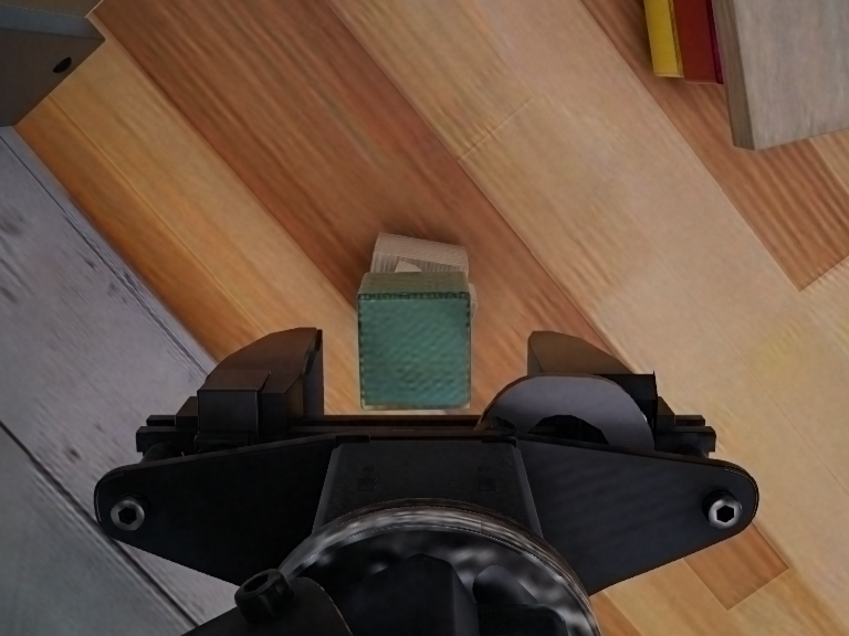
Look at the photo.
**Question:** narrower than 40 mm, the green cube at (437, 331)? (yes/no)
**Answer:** Yes.

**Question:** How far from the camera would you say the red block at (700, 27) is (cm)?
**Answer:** 24.2 cm from the camera.

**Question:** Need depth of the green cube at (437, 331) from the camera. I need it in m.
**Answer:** About 0.229 m.

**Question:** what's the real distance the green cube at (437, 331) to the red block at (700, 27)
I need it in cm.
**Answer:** Somewhere around 10.5 cm.

